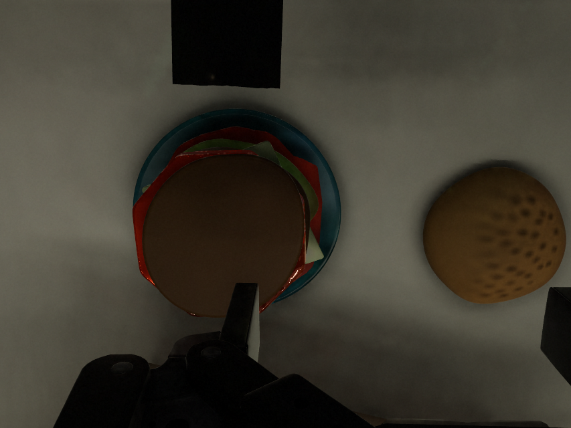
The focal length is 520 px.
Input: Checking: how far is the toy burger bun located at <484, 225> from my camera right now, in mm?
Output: Somewhere near 239 mm.
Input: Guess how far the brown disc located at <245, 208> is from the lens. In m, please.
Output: Roughly 0.190 m.
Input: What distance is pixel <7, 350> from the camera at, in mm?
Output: Estimated at 274 mm.
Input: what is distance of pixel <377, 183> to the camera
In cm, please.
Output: Roughly 25.4 cm.
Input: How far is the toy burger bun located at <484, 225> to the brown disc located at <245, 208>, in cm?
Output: They're about 11.7 cm apart.
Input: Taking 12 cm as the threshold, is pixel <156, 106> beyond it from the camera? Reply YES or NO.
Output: YES.
